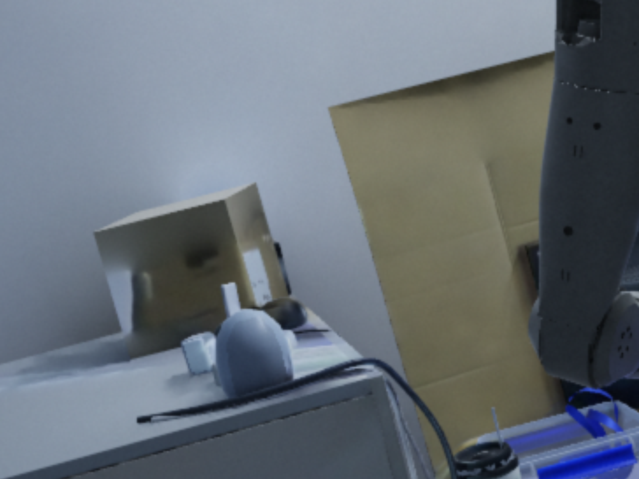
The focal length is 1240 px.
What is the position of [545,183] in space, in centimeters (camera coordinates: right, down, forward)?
(23.7, -5.9, 131.0)

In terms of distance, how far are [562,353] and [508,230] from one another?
0.727m

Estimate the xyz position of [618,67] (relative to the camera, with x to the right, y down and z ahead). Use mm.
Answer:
(296, -171, 1232)

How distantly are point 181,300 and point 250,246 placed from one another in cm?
14.8

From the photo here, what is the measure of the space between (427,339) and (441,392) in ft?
0.291

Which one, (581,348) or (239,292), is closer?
(581,348)

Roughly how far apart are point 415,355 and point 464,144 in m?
0.357

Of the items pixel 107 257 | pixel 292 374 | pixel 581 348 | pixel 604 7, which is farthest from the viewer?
pixel 107 257

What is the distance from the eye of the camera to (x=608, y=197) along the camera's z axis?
4.168 ft

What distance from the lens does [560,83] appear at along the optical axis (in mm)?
1277

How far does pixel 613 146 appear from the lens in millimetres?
1255

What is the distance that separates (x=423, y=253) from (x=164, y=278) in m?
0.426

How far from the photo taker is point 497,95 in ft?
6.795

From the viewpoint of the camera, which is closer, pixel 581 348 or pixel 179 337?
pixel 581 348

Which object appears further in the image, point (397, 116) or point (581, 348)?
point (397, 116)

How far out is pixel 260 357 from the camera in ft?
4.852

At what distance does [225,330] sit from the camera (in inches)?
59.14

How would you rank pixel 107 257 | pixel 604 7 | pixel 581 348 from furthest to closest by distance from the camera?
1. pixel 107 257
2. pixel 581 348
3. pixel 604 7

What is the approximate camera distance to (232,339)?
1488 millimetres

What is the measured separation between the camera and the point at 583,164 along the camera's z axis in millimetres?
1266

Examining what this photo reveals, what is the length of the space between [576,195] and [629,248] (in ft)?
0.288

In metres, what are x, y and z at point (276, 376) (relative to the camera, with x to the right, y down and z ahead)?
(-0.052, 0.163, 1.488)

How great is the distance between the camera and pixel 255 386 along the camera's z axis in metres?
1.483
